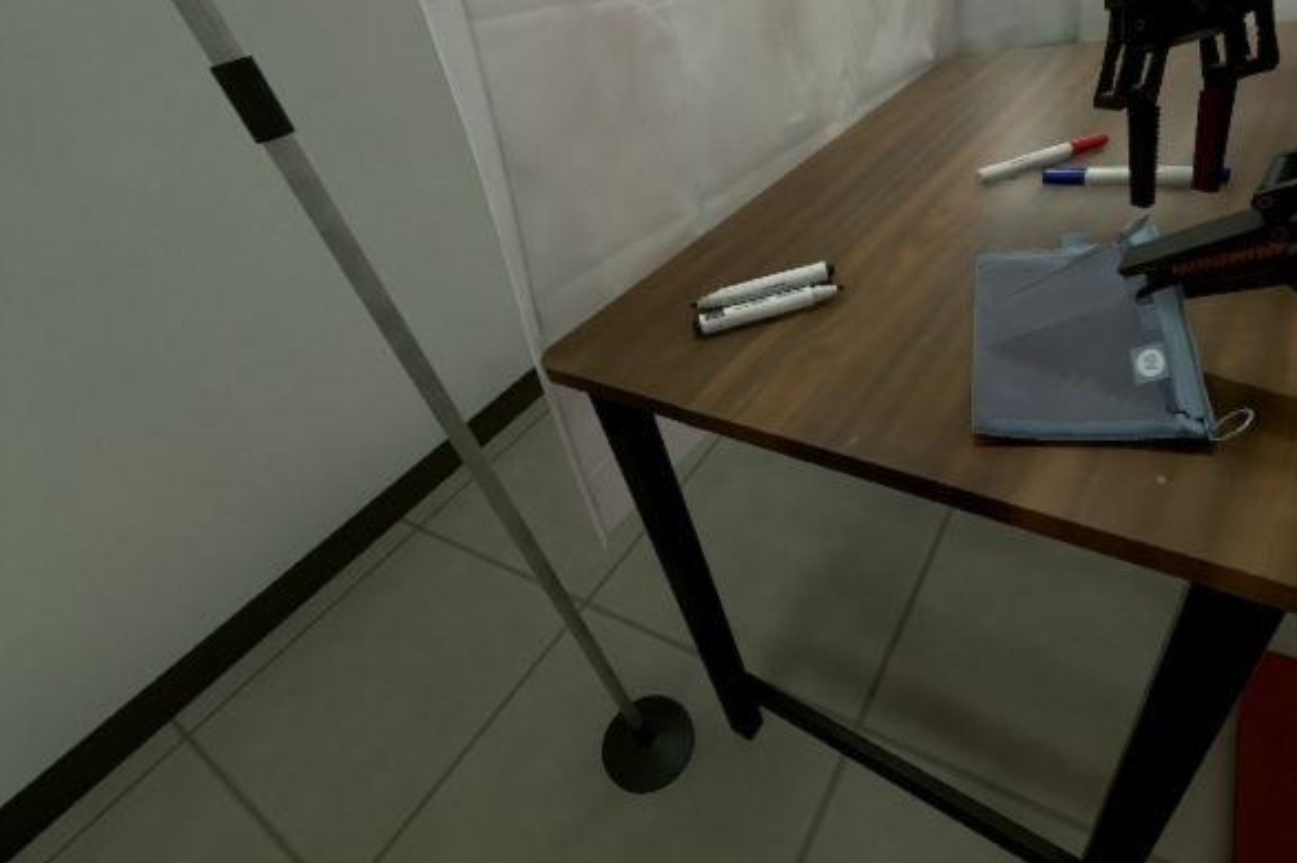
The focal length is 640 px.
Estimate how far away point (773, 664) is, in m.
1.127
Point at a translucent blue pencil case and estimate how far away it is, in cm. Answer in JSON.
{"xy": [1070, 383], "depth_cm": 39.7}
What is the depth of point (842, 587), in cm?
121.9
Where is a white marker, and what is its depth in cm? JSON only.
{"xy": [786, 277], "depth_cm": 58.3}
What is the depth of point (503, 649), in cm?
128.7
